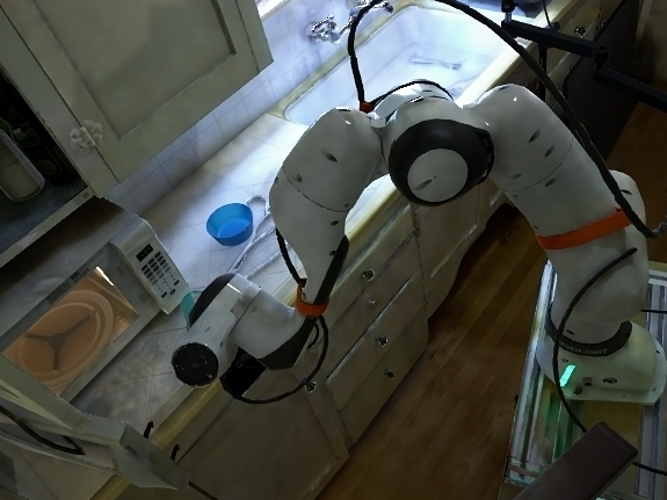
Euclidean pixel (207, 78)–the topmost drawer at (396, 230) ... 0.63 metres
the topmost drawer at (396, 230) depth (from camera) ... 1.48 metres
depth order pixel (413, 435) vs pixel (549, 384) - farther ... pixel (413, 435)
